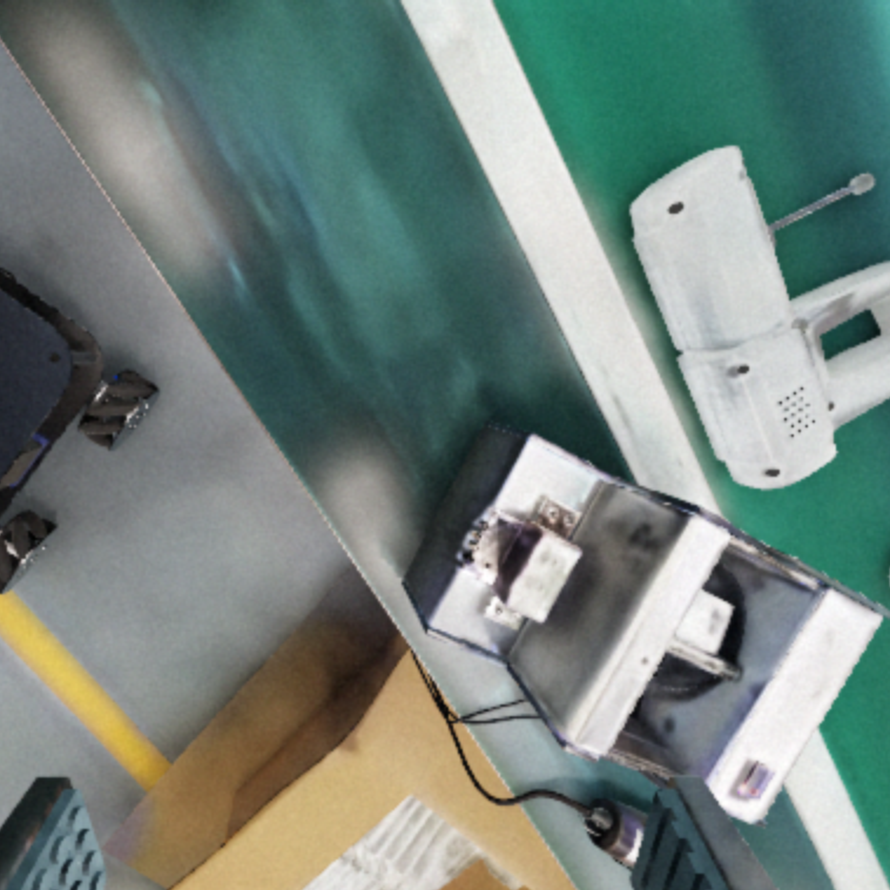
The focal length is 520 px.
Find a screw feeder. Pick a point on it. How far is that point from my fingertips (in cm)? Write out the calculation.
Where the fingertips would meet: at (371, 750), depth ≈ 9.7 cm
Screw feeder: at (738, 651), depth ≈ 26.8 cm
Forward = object depth − fingertip depth = 26.8 − 9.7 = 17.1 cm
Right of the fingertips ≈ 18.4 cm
Down from the fingertips ≈ 4.8 cm
Straight-line distance = √(forward² + right² + down²) = √(17.1² + 18.4² + 4.8²) = 25.6 cm
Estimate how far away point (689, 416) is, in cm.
38.9
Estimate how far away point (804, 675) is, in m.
0.25
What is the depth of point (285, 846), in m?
0.77
